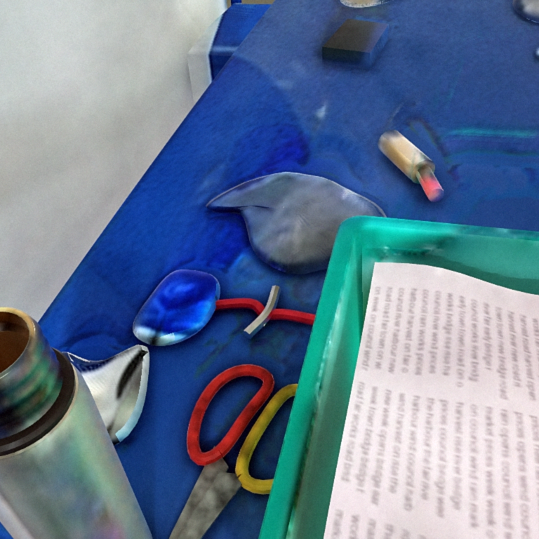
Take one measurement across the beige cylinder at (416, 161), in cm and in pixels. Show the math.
True span ≈ 3.2 cm
Edges: (404, 173), (424, 154)
Span in the image = sqrt((424 - 404)^2 + (173 - 154)^2) = 28 px
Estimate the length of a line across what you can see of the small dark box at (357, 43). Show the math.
True span ≈ 10.3 cm
Edges: (327, 40), (383, 47)
Span in the image = sqrt((383 - 327)^2 + (47 - 40)^2) = 56 px
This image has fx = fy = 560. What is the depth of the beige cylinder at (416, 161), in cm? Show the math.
Depth = focal length * true span / span in the image = 560 * 3.2 / 28 = 64.0 cm
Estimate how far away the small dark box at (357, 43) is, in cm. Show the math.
Depth = focal length * true span / span in the image = 560 * 10.3 / 56 = 103.0 cm
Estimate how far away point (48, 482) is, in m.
0.253
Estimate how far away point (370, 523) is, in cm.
23.1
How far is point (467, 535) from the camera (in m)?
0.232
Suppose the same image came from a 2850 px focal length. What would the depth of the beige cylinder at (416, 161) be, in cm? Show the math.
Depth = focal length * true span / span in the image = 2850 * 3.2 / 28 = 325.7 cm
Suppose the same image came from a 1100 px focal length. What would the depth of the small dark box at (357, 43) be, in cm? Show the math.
Depth = focal length * true span / span in the image = 1100 * 10.3 / 56 = 202.3 cm
